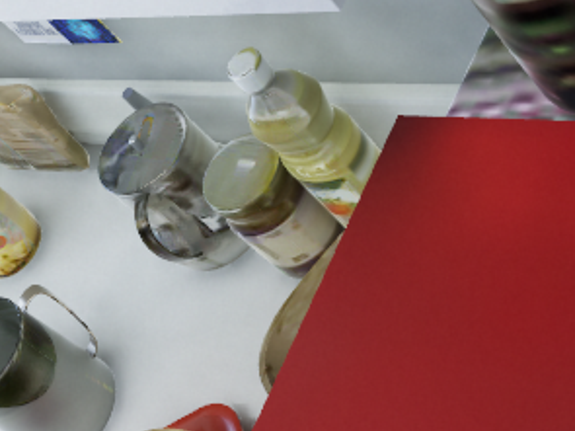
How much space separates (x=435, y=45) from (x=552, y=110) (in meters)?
0.564

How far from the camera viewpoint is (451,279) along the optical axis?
0.423 m

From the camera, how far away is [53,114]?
138.2 cm

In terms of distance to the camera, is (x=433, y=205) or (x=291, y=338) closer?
(x=433, y=205)

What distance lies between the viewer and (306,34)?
1116 mm

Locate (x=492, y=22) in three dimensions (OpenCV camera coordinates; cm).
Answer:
(6.5, -6.1, 46.6)

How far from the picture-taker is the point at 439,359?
409 millimetres

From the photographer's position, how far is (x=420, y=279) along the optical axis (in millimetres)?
429

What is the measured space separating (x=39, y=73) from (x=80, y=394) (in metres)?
0.348

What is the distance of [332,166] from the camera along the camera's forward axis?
1108 millimetres

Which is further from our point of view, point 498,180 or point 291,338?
point 291,338

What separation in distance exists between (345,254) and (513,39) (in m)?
0.088

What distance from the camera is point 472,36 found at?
102.6 cm

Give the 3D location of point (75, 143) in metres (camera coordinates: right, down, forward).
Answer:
(-0.208, -0.070, 1.408)

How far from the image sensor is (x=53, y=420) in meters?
1.203

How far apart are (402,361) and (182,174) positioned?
2.586 feet

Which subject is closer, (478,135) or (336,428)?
(336,428)

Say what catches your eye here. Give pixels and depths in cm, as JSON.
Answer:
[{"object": "oil bottle", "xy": [345, 153], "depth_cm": 110.9}]
